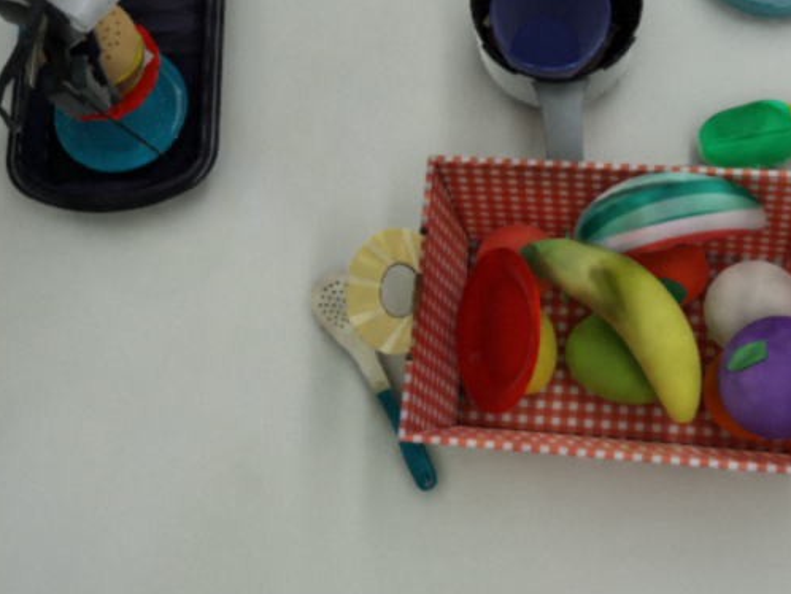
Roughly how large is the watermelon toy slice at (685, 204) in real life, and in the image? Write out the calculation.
Real span ~ 11.0 cm
Opposite edges: (575, 227), (751, 192)
Span in the image = sqrt((751 - 575)**2 + (227 - 192)**2) = 179 px
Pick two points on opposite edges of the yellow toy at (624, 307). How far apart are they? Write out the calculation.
Real span ~ 12.3 cm
Opposite edges: (558, 238), (700, 386)
Span in the image = sqrt((700 - 558)**2 + (386 - 238)**2) = 205 px
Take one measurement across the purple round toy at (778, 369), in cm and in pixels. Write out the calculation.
Real span ~ 7.1 cm
Opposite edges: (778, 316), (778, 439)
Span in the image = 439 - 316 = 123 px
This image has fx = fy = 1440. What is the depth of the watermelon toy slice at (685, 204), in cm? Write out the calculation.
Depth = focal length * real span / span in the image = 1440 * 11.0 / 179 = 88.5 cm
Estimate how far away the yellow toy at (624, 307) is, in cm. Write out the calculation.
Depth = focal length * real span / span in the image = 1440 * 12.3 / 205 = 86.4 cm
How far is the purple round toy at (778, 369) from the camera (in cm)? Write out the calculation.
Depth = focal length * real span / span in the image = 1440 * 7.1 / 123 = 83.1 cm
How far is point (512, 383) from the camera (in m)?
0.888
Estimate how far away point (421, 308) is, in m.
0.883
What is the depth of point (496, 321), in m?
0.916
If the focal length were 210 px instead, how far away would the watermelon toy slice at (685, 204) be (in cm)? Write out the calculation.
Depth = focal length * real span / span in the image = 210 * 11.0 / 179 = 12.9 cm
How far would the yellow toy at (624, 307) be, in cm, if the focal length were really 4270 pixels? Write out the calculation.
Depth = focal length * real span / span in the image = 4270 * 12.3 / 205 = 256.2 cm
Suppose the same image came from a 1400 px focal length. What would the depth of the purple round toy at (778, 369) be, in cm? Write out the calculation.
Depth = focal length * real span / span in the image = 1400 * 7.1 / 123 = 80.8 cm
